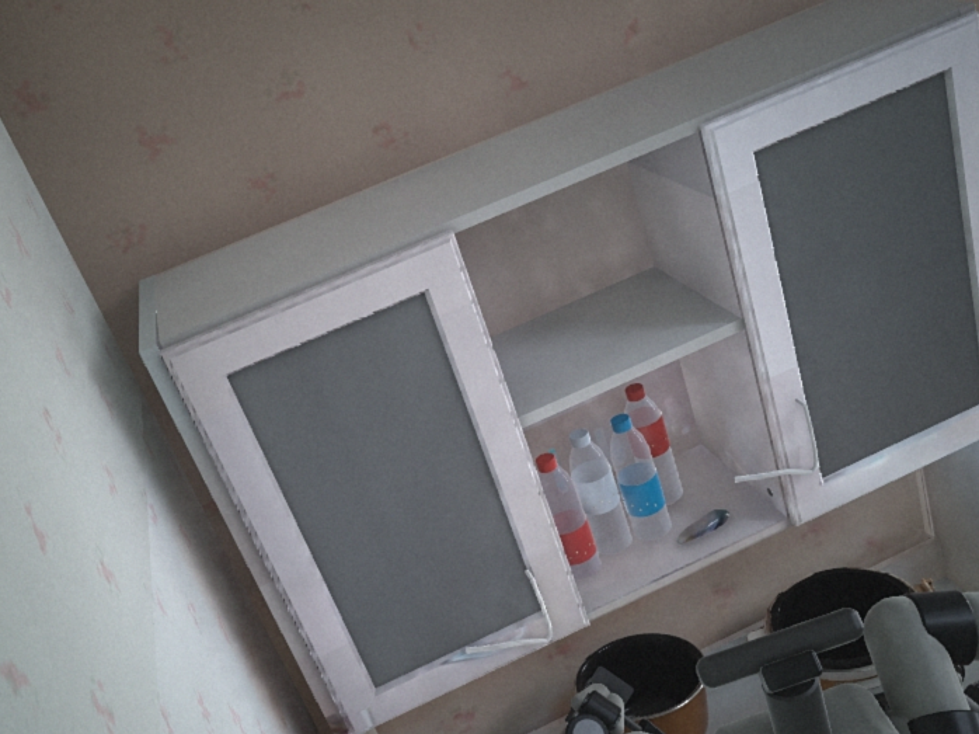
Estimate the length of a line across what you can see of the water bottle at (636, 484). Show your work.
Physical span: about 6.3 cm
Edge pixels: (619, 489), (659, 478)
Span in the image = sqrt((659 - 619)^2 + (489 - 478)^2) = 41 px
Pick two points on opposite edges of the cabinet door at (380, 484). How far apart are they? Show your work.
Physical span: about 38.2 cm
Edge pixels: (255, 544), (518, 419)
Span in the image = sqrt((518 - 255)^2 + (544 - 419)^2) = 291 px
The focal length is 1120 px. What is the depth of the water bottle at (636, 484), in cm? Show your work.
Depth = focal length * physical span / span in the image = 1120 * 6.3 / 41 = 172.1 cm
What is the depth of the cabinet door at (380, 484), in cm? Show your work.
Depth = focal length * physical span / span in the image = 1120 * 38.2 / 291 = 147.0 cm
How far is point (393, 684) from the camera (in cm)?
160.5
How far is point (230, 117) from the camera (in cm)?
156.2
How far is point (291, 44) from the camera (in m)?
1.549
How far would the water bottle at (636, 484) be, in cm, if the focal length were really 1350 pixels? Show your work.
Depth = focal length * physical span / span in the image = 1350 * 6.3 / 41 = 207.4 cm
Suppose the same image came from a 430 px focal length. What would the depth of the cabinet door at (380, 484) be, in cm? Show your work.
Depth = focal length * physical span / span in the image = 430 * 38.2 / 291 = 56.4 cm
